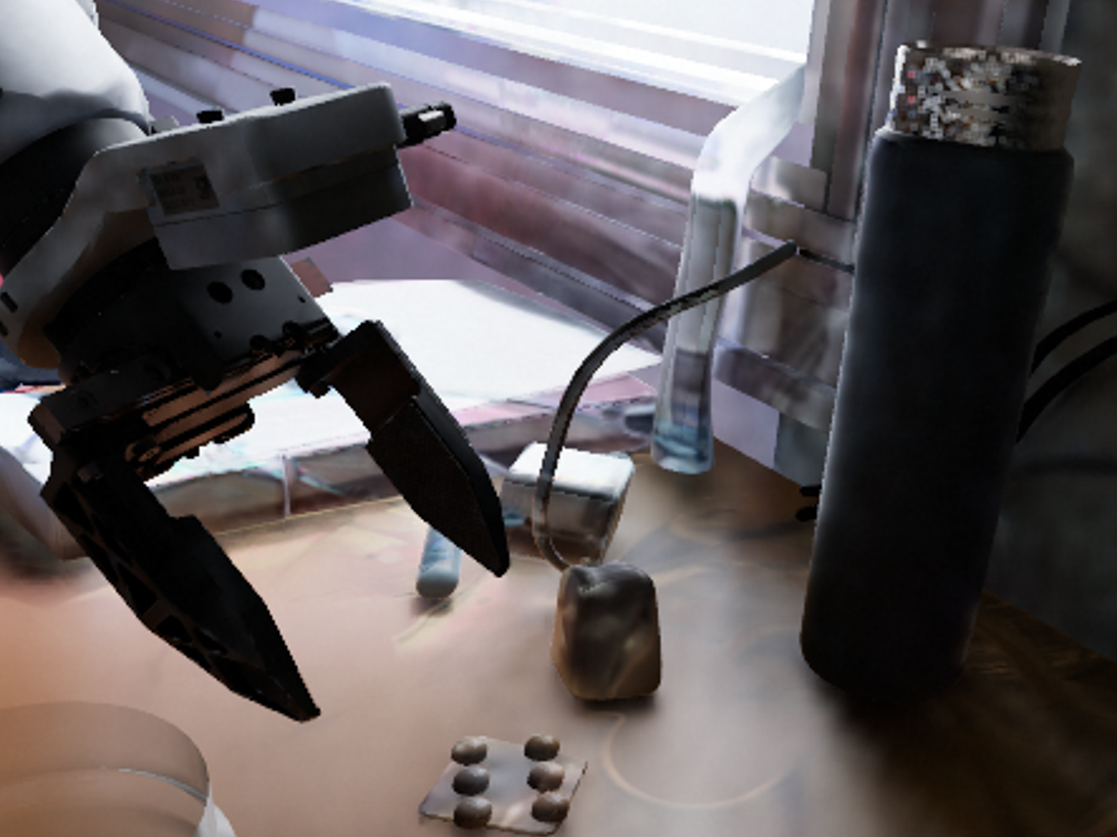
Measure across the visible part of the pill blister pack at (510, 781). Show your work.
Physical span ≈ 4.1 cm
Edges: (441, 774), (577, 789)
Span in the image = √((577 - 441)² + (789 - 774)²) = 137 px
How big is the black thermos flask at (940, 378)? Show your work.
Physical span ≈ 20.6 cm
Edges: (893, 700), (989, 45)
Span in the image = √((989 - 893)² + (700 - 45)²) = 662 px
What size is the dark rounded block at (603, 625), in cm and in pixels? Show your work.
Physical span ≈ 4.4 cm
Edges: (599, 567), (609, 698)
Span in the image = √((609 - 599)² + (698 - 567)²) = 131 px
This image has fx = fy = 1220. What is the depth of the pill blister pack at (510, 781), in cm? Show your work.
Depth = focal length · physical span / span in the image = 1220 · 4.1 / 137 = 36.5 cm
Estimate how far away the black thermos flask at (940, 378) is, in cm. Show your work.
Depth = focal length · physical span / span in the image = 1220 · 20.6 / 662 = 38.0 cm
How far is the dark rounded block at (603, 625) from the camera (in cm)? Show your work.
Depth = focal length · physical span / span in the image = 1220 · 4.4 / 131 = 41.0 cm
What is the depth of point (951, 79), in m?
0.338
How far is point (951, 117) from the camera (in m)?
0.342
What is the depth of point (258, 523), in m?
0.501
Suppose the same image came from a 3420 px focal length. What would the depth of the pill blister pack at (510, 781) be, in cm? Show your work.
Depth = focal length · physical span / span in the image = 3420 · 4.1 / 137 = 102.4 cm
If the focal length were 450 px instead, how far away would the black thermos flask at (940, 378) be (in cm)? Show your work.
Depth = focal length · physical span / span in the image = 450 · 20.6 / 662 = 14.0 cm
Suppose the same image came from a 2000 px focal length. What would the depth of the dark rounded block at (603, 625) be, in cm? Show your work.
Depth = focal length · physical span / span in the image = 2000 · 4.4 / 131 = 67.2 cm
